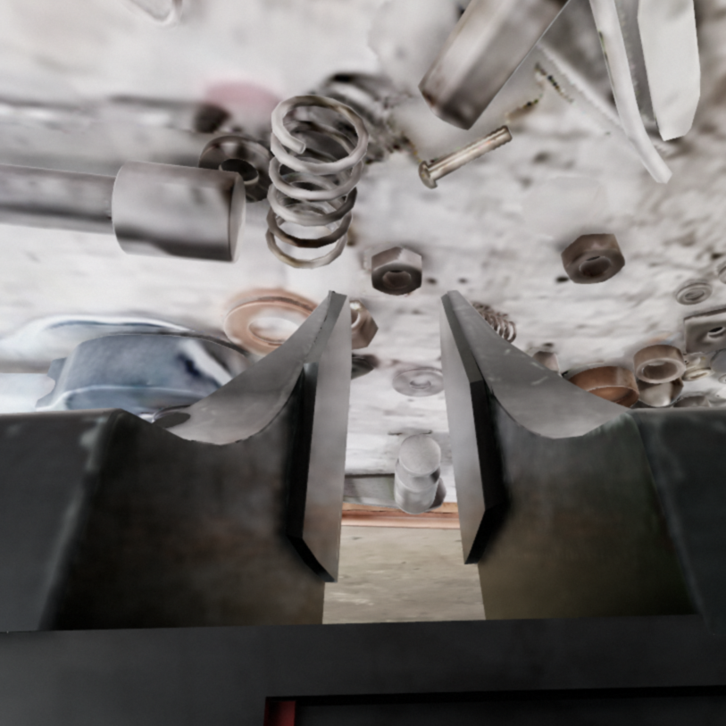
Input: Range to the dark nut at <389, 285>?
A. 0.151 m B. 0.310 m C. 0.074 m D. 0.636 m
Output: A.
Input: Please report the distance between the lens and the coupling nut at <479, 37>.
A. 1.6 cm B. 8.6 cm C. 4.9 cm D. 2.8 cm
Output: B.
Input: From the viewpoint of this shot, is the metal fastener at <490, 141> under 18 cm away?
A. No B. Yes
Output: B.
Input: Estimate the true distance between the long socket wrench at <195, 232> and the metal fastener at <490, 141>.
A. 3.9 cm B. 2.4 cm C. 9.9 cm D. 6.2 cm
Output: D.
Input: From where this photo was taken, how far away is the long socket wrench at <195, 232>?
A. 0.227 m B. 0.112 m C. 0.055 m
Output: B.
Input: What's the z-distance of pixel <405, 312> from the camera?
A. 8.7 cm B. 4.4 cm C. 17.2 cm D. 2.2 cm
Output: C.
